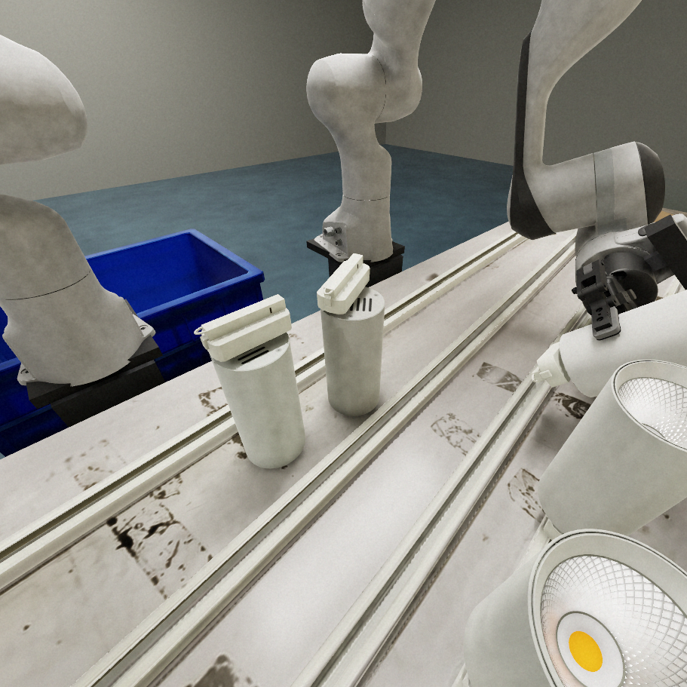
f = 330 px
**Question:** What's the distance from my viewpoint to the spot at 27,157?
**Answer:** I'd say 0.392 metres.

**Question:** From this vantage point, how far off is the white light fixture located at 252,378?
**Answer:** That's 0.310 metres.

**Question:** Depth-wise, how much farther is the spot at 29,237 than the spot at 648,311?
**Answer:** Around 0.110 metres, I think.

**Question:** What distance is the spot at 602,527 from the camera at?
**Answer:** Looks like 0.260 metres.

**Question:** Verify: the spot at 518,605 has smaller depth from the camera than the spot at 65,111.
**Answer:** Yes.

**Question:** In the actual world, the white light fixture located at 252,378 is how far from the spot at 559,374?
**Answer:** It comes to 0.322 metres.

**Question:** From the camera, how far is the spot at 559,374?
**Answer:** 0.352 metres or so.

